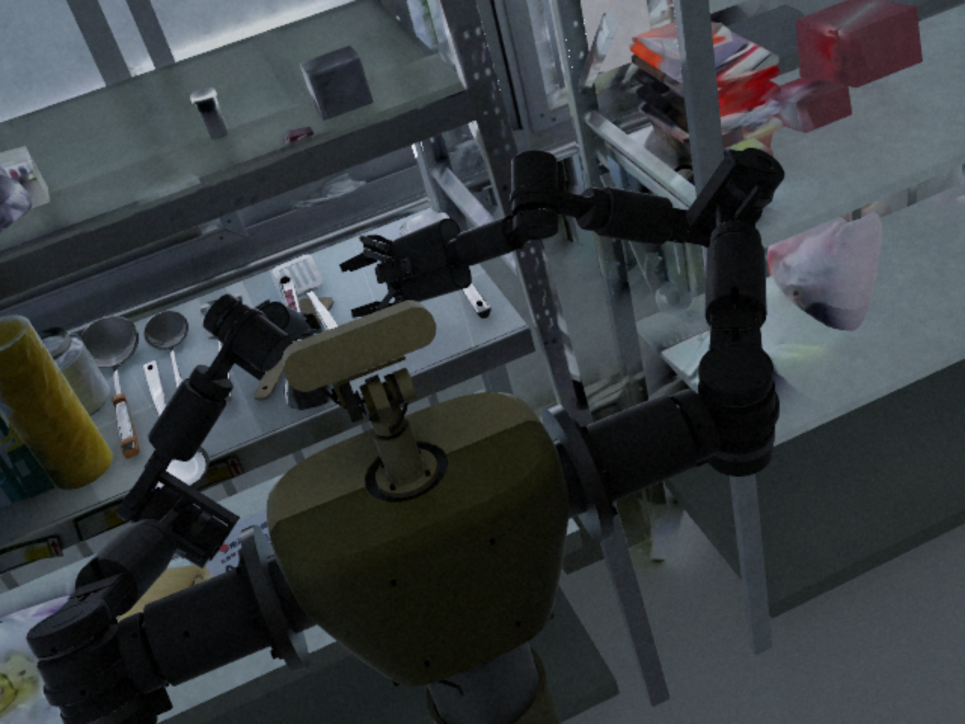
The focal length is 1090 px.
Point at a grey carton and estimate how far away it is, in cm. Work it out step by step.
Position in the image: (329, 85)
Endpoints: (327, 54), (347, 111)
Apparent span = √((347 − 327)² + (111 − 54)²) = 60 px
Real span ≈ 8.1 cm
Depth = focal length × real span / apparent span = 1090 × 8.1 / 60 = 147.2 cm
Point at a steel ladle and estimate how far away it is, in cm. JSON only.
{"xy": [119, 337], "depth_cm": 194.9}
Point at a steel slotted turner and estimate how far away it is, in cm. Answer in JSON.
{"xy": [320, 311], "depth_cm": 186.1}
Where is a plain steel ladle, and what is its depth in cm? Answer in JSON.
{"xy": [169, 334], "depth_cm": 194.6}
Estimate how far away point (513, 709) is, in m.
1.341
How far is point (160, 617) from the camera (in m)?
1.148
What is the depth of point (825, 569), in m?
2.436
